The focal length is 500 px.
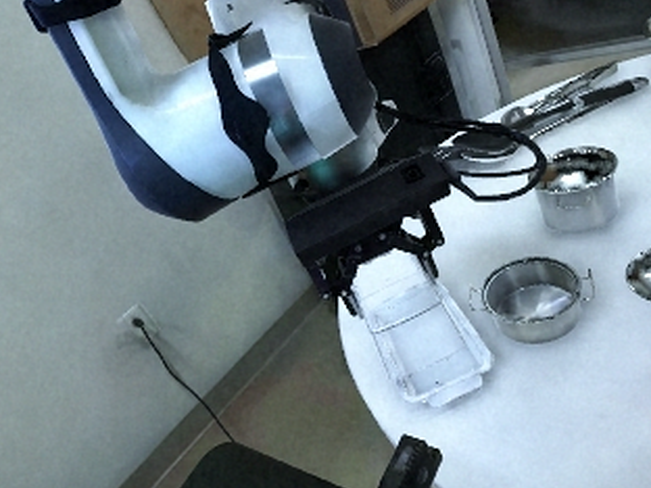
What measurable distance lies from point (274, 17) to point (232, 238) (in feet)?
4.63

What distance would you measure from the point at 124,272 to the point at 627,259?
4.246ft

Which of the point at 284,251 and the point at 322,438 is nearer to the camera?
the point at 322,438

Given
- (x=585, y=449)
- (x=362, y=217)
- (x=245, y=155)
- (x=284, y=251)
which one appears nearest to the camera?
(x=245, y=155)

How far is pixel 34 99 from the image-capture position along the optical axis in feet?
4.10

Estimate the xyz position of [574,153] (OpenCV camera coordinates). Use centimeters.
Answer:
(32.0, -11.8, 63.5)

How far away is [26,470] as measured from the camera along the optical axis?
4.441 ft

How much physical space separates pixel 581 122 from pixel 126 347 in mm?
1319

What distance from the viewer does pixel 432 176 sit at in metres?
0.38

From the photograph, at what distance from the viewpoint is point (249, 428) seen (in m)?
1.63

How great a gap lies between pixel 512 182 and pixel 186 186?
23.13 inches

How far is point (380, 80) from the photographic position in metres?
1.13

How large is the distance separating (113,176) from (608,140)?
1223 millimetres

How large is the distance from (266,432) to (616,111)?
1.30m

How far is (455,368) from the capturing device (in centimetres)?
53.3

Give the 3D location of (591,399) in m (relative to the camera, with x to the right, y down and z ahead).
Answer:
(0.234, 0.135, 0.447)

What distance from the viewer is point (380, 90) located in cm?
113.5

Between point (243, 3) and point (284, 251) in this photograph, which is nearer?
point (243, 3)

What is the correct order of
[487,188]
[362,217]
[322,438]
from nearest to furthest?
[362,217]
[487,188]
[322,438]

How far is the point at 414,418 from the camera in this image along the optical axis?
509 millimetres

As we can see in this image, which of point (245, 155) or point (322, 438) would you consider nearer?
point (245, 155)

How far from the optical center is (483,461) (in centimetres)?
44.5

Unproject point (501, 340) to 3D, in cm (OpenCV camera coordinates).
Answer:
(18.8, 10.2, 53.8)
